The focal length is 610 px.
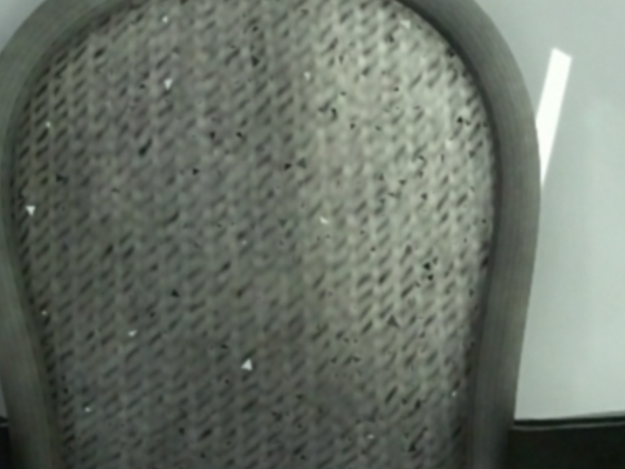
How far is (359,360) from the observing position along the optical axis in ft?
0.291

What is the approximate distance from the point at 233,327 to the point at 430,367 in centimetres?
3.0

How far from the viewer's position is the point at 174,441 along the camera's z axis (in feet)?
0.289

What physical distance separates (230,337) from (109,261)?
0.021 metres

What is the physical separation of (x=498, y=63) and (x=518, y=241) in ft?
0.089

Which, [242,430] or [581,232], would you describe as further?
[581,232]

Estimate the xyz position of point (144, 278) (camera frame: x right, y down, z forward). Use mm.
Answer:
(-24, 7, 87)

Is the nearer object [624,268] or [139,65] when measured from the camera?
[139,65]

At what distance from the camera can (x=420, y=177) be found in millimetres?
90

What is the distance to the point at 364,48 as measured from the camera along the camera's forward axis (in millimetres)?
88

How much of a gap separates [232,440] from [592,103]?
103mm

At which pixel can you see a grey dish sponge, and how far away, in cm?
(222, 392), 8.8 cm

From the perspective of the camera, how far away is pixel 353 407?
0.089 meters

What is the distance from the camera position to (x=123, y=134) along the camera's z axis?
8.7 centimetres

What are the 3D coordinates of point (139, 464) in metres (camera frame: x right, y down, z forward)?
(-0.026, 0.037, 0.088)

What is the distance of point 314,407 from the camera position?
8.8cm

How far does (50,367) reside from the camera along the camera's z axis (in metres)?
0.088
